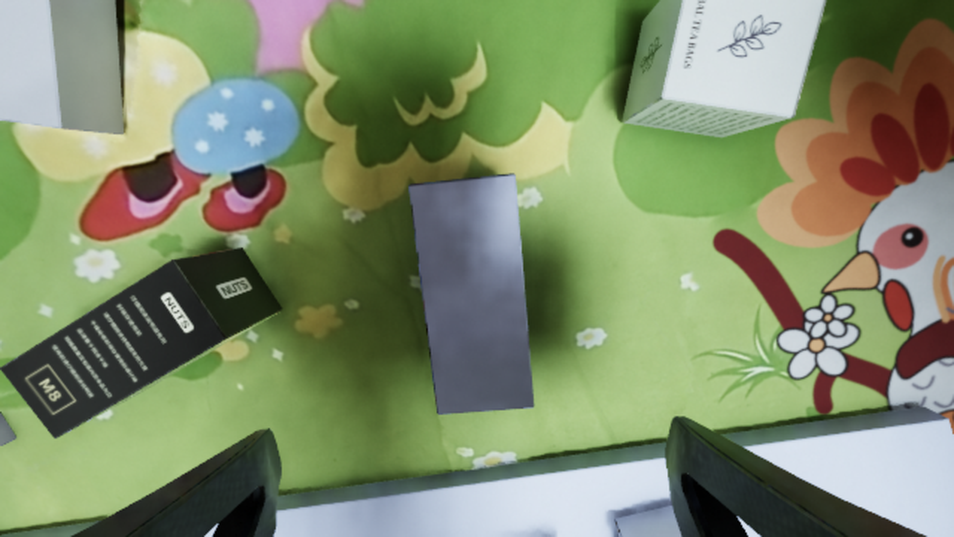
Which way is the black box seen at (84, 357) from the gripper, left or right?
left
Which way is pixel (698, 35) from the gripper, left or right?
right
Which way is pixel (187, 352) from the gripper, left or right?
left
Which way is pixel (599, 285) from the gripper, left or right?
right
I need to line up with the white box seen at (479, 354). How far sideways in centimeters?
0.3 to the right
How far in the gripper's pointing direction does the black box seen at (84, 357) lie beyond the fingertips in centimeters? Digits only.
5.6
